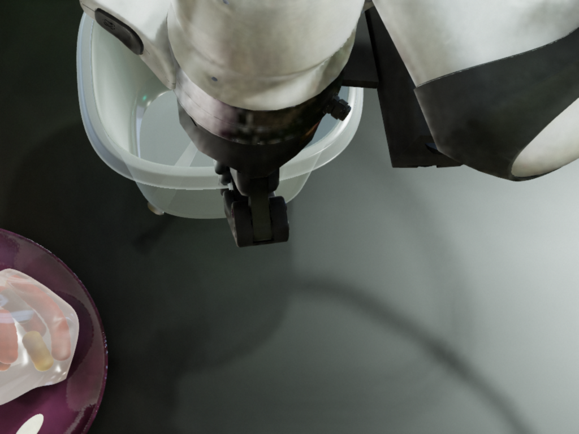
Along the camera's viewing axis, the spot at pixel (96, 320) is 1.29 metres out.
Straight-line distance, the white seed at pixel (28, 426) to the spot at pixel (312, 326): 0.18 metres.
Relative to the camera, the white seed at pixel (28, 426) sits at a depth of 1.28 metres.
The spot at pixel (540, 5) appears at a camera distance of 0.95 metres.
